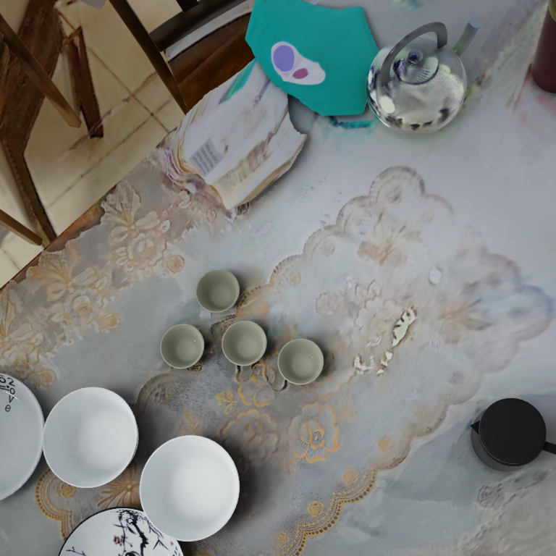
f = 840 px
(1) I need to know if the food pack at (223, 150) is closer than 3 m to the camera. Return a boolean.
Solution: true
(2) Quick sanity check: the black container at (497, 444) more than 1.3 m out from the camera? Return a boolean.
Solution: false
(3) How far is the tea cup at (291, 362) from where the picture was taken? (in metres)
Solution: 1.15 m
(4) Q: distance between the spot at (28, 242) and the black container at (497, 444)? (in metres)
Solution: 1.40 m
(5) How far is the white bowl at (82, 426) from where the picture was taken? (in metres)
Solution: 1.17 m
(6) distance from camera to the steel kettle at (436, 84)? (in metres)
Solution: 1.12 m
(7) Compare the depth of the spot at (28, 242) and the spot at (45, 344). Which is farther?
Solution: the spot at (28, 242)
